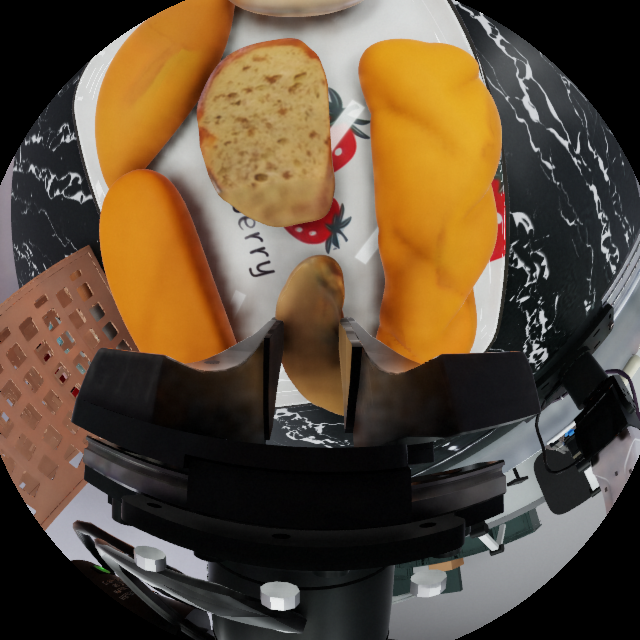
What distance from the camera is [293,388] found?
0.205 metres

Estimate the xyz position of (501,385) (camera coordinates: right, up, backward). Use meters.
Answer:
(0.028, -0.010, -0.029)

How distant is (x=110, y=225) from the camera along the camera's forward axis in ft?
0.278

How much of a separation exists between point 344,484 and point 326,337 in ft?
0.374

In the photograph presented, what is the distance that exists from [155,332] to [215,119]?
0.409 feet

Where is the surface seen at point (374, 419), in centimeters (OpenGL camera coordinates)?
(1.8, -3.2, -7.2)

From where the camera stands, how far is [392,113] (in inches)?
2.96

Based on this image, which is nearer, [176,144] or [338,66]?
[338,66]

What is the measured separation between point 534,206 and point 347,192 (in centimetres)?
14.5

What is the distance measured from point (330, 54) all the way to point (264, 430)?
20.4 centimetres

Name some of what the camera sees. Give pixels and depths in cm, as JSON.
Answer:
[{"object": "smooth long bread loaf", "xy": [138, 267], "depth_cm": 10.0}, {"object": "bread slice", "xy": [279, 132], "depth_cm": 8.7}, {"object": "braided long bread", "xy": [410, 149], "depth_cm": 8.0}]

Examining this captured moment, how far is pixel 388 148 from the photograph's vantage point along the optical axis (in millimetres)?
85

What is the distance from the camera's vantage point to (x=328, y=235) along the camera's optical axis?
0.134 meters

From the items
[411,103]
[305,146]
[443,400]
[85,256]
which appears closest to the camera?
[443,400]

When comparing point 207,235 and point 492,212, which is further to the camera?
point 207,235

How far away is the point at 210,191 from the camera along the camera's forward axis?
11.8 cm

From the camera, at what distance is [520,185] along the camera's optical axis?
10.6 centimetres

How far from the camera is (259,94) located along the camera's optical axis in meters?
0.075
